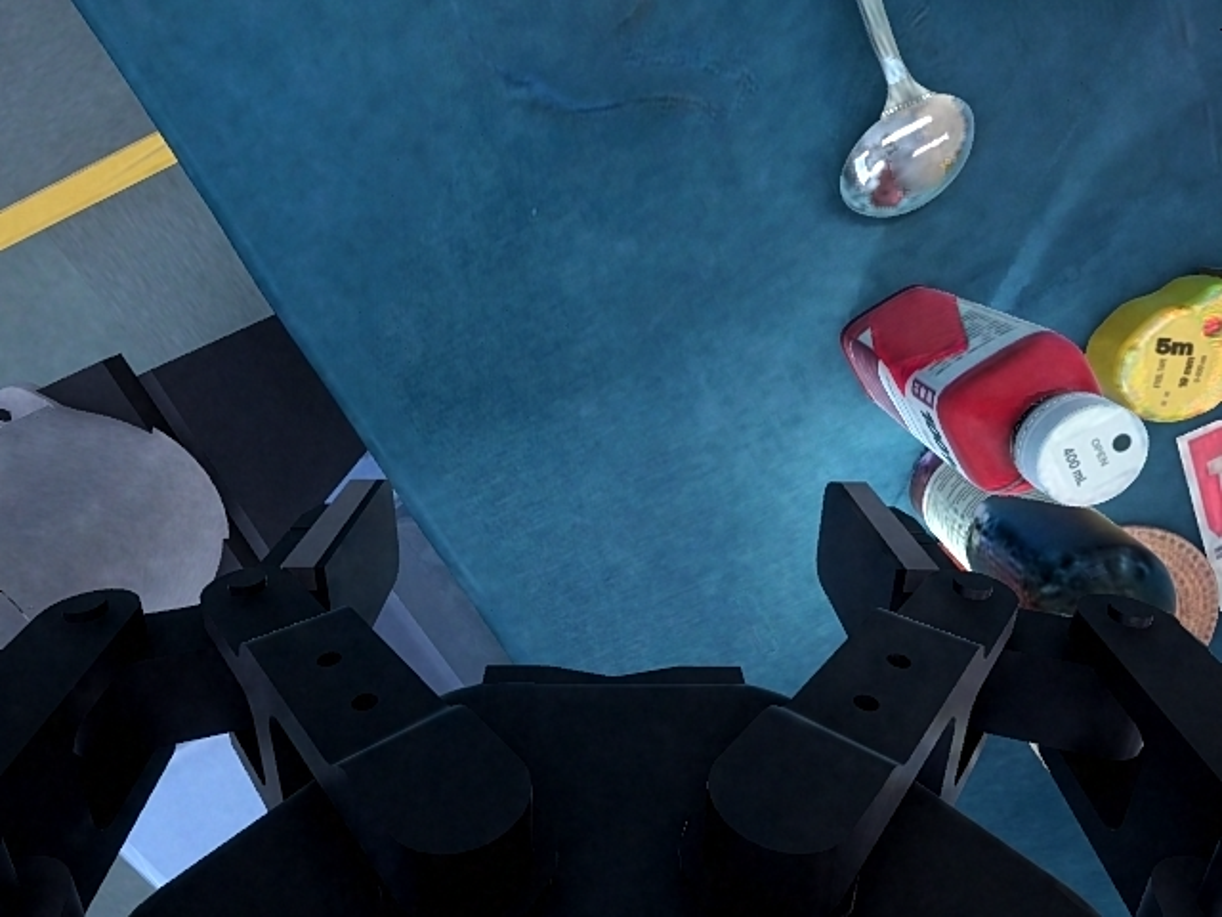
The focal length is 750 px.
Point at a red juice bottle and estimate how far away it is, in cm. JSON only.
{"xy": [909, 350], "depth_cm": 35.7}
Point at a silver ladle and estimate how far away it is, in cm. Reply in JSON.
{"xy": [919, 157], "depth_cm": 36.7}
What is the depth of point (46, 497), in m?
0.37
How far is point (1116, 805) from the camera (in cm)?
9.4
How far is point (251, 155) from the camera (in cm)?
40.2
